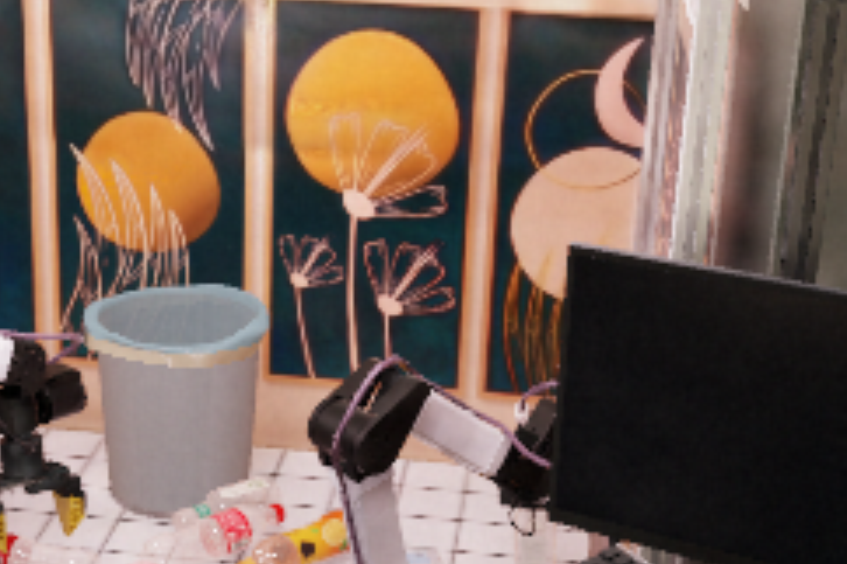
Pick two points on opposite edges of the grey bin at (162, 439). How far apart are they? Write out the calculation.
Real span ≈ 21.6 cm
Edge pixels: (105, 434), (252, 434)
Span in the image = 252 − 105 = 147 px
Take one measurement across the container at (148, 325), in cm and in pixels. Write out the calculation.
Real span ≈ 26.7 cm
Edge pixels: (84, 325), (268, 325)
Span in the image = 268 − 84 = 184 px
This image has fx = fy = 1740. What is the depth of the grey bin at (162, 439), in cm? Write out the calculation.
Depth = focal length × real span ÷ span in the image = 1740 × 21.6 ÷ 147 = 255.7 cm
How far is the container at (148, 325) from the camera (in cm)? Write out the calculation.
Depth = focal length × real span ÷ span in the image = 1740 × 26.7 ÷ 184 = 252.5 cm
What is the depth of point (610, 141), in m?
2.617
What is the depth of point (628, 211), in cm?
265.1
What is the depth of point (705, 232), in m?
1.561
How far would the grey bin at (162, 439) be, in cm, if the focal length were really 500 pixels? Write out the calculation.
Depth = focal length × real span ÷ span in the image = 500 × 21.6 ÷ 147 = 73.5 cm
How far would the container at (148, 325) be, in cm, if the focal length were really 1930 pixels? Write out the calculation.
Depth = focal length × real span ÷ span in the image = 1930 × 26.7 ÷ 184 = 280.1 cm
